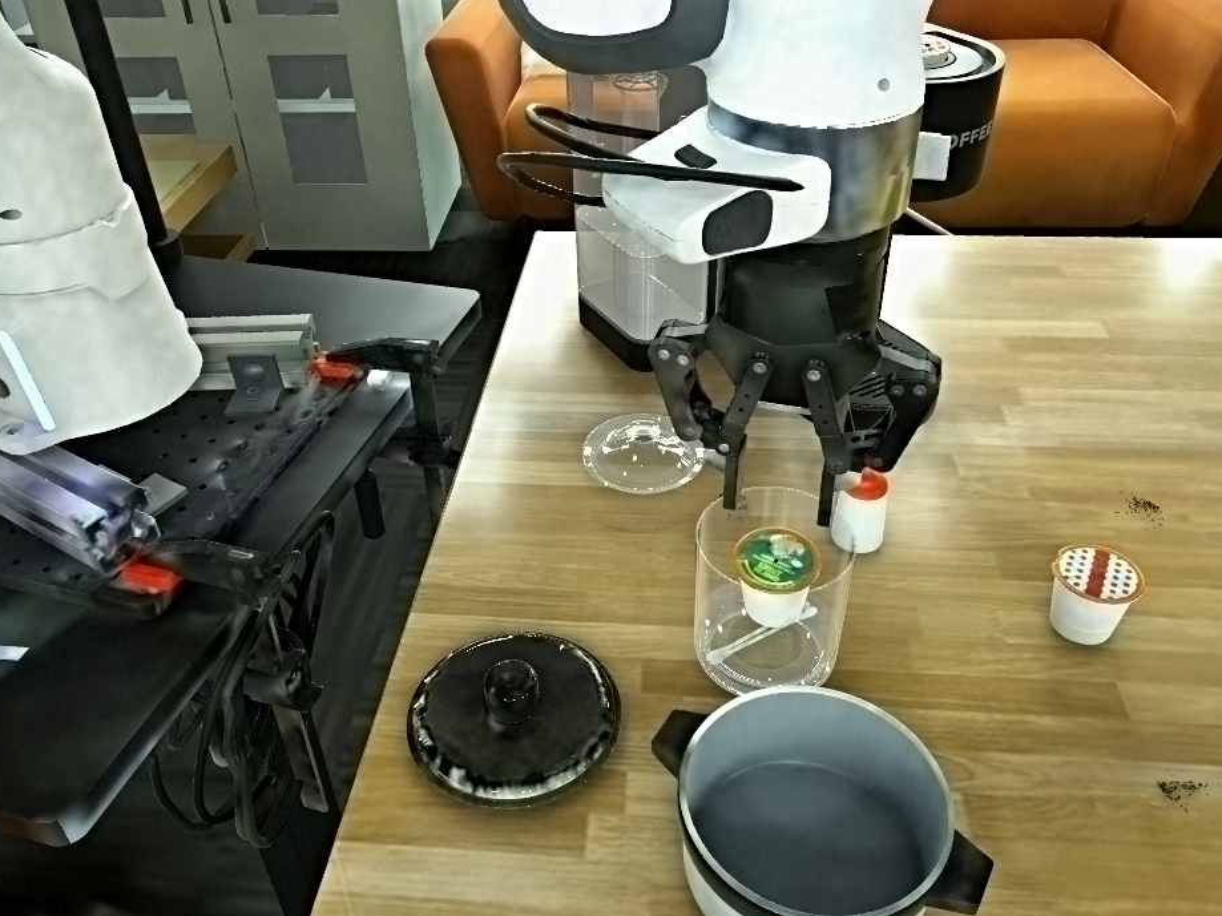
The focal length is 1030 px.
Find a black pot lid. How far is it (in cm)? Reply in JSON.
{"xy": [491, 743], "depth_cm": 56.5}
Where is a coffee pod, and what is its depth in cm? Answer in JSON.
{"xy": [1092, 569], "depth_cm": 61.4}
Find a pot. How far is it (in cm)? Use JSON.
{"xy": [806, 876], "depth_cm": 51.0}
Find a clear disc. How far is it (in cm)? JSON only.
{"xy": [649, 448], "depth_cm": 77.0}
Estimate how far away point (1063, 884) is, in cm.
50.5
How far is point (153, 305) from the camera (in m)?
0.732
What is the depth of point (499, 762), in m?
0.556
